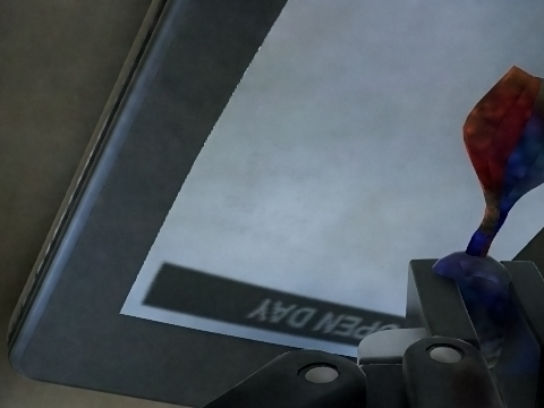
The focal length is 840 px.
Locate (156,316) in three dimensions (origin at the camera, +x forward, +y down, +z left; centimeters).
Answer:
(22.7, 3.0, 3.1)

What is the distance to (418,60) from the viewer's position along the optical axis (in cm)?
17.9

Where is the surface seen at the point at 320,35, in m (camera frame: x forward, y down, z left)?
(0.172, -0.035, -0.010)

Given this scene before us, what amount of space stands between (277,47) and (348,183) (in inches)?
1.69

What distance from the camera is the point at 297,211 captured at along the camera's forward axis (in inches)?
8.11

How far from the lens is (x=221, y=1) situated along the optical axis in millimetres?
165

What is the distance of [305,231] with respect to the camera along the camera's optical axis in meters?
0.21

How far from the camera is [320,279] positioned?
0.736 feet

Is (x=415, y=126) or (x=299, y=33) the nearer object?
(x=299, y=33)

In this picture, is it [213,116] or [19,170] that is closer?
[213,116]

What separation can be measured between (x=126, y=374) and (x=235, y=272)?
0.168 ft

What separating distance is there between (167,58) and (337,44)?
0.04 metres

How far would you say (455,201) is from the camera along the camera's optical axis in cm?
21.0

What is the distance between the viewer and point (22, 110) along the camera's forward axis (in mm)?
199

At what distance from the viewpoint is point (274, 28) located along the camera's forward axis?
0.558ft

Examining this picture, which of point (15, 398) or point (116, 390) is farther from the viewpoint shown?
point (15, 398)

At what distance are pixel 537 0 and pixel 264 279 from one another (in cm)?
9.8

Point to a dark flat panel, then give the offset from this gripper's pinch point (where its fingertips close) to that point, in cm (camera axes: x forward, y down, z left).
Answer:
(87,253), offset (3.9, -0.9, 8.4)
